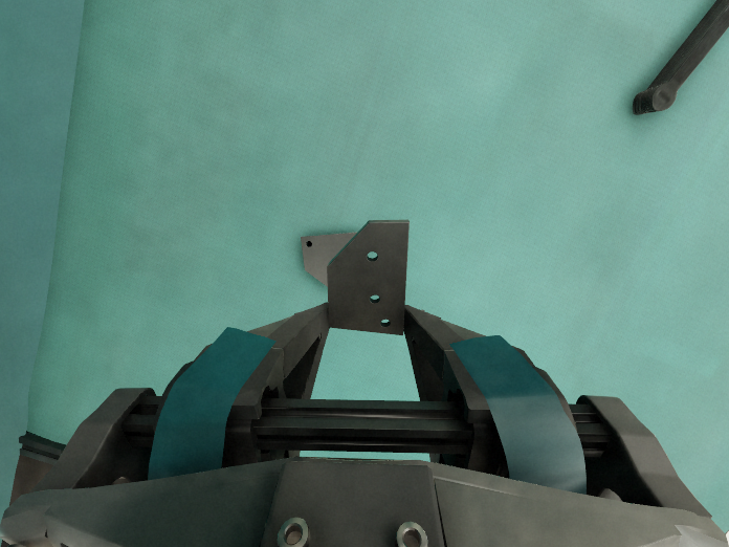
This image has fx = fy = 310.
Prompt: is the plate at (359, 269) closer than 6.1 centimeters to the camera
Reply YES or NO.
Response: NO

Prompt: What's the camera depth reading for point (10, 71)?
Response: 21.3 centimeters

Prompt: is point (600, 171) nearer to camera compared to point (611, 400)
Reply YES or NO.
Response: NO

